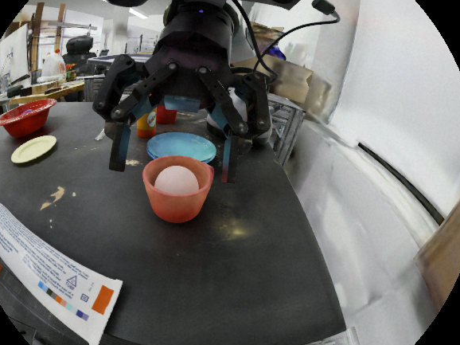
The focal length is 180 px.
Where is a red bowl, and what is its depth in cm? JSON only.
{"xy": [27, 127], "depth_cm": 20.1}
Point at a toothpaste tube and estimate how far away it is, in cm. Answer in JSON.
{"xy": [65, 281], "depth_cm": 6.6}
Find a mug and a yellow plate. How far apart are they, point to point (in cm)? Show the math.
Mug: at (181, 209), depth ≈ 13.1 cm
Yellow plate: at (24, 150), depth ≈ 16.9 cm
Offset across the image ≈ 32.0 cm
Depth offset = 16.9 - 13.1 = 3.8 cm
Total distance = √(offset across the image² + depth offset²) = √(32.0² + 3.8²) = 32.2 cm
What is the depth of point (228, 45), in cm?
13.6
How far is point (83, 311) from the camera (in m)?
0.060
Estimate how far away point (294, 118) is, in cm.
49.9
